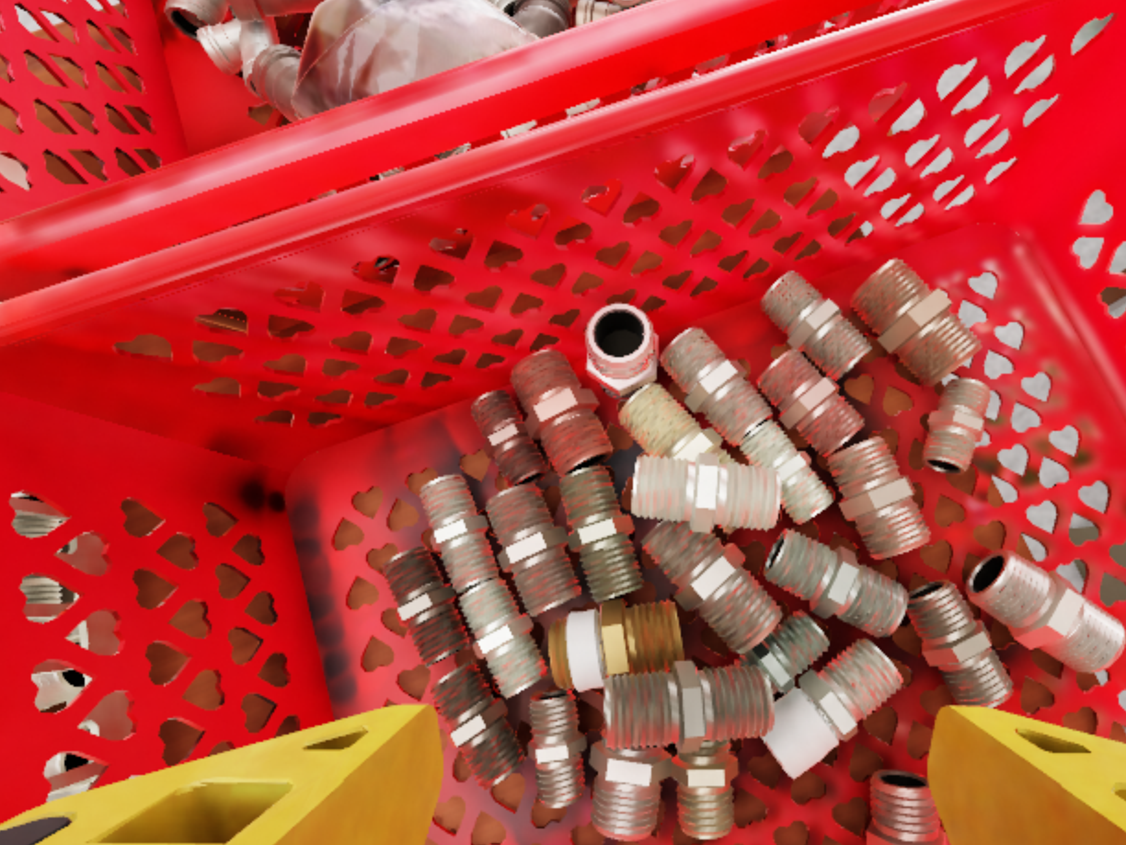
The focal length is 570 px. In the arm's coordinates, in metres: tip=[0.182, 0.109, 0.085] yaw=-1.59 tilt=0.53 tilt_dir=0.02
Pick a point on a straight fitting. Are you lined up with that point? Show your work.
Straight fitting: pixel (828, 416)
Spot straight below the gripper: (670, 645)
Error right in the picture ≈ 0.053 m
Error up in the picture ≈ 0.071 m
Picture right, in the arm's axes = (cos(yaw), sin(yaw)) = (cos(-1.59), sin(-1.59)) = (-0.019, -1.000)
Picture up, in the arm's axes = (-sin(yaw), cos(yaw)) = (1.000, -0.019)
Move = error right * picture right + error up * picture up = 0.053 * (-0.019, -1.000) + 0.071 * (1.000, -0.019) = (0.070, -0.054) m
Target = tip + move = (0.182, 0.109) + (0.070, -0.054) = (0.252, 0.055) m
Distance to move = sqrt(0.070^2 + (-0.054)^2) = 0.088 m
Lined up (within 0.02 m)? 0.088 >= 0.02, so no
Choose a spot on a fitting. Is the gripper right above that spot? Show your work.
Fitting: pixel (786, 297)
Spot straight below the gripper: (670, 645)
Error right in the picture ≈ 0.041 m
Error up in the picture ≈ 0.115 m
Picture right, in the arm's axes = (cos(yaw), sin(yaw)) = (cos(-1.59), sin(-1.59)) = (-0.019, -1.000)
Picture up, in the arm's axes = (-sin(yaw), cos(yaw)) = (1.000, -0.019)
Move = error right * picture right + error up * picture up = 0.041 * (-0.019, -1.000) + 0.115 * (1.000, -0.019) = (0.114, -0.043) m
Target = tip + move = (0.182, 0.109) + (0.114, -0.043) = (0.296, 0.066) m
Distance to move = sqrt(0.114^2 + (-0.043)^2) = 0.122 m
Lined up (within 0.02 m)? 0.122 >= 0.02, so no
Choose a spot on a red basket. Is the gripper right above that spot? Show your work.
Red basket: pixel (118, 420)
Spot straight below the gripper: (670, 645)
Error right in the picture ≈ -0.148 m
Error up in the picture ≈ 0.061 m
Picture right, in the arm's axes = (cos(yaw), sin(yaw)) = (cos(-1.59), sin(-1.59)) = (-0.019, -1.000)
Picture up, in the arm's axes = (-sin(yaw), cos(yaw)) = (1.000, -0.019)
Move = error right * picture right + error up * picture up = -0.148 * (-0.019, -1.000) + 0.061 * (1.000, -0.019) = (0.064, 0.147) m
Target = tip + move = (0.182, 0.109) + (0.064, 0.147) = (0.246, 0.256) m
Distance to move = sqrt(0.064^2 + 0.147^2) = 0.160 m
Lined up (within 0.02 m)? 0.160 >= 0.02, so no
